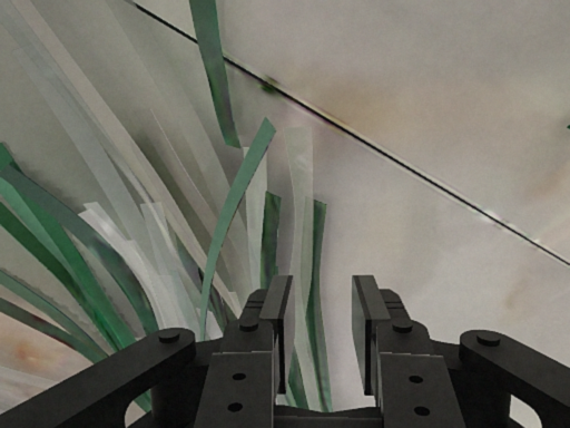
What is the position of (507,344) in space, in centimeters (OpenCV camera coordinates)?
(4.9, 2.9, 10.3)

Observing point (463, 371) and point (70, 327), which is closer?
point (463, 371)

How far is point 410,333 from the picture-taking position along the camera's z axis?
0.360ft

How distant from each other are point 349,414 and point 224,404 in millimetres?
23

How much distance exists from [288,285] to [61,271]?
6.20 inches

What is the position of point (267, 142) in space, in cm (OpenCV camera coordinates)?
(-0.6, -2.6, 16.7)

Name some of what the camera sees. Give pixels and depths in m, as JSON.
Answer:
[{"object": "green strip", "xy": [242, 178], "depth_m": 0.182}, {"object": "translucent grey strip", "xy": [23, 32], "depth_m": 0.153}]

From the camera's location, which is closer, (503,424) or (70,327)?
(503,424)

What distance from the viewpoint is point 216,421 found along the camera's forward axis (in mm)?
72

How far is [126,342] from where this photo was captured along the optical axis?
295 mm

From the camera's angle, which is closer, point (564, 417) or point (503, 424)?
point (564, 417)

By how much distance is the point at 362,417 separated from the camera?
8.3cm

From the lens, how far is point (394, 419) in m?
0.07

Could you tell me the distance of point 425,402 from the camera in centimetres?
7.6

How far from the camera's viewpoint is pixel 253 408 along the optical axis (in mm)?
75

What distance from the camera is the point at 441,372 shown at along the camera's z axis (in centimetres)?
8.4

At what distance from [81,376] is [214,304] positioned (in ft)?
0.57
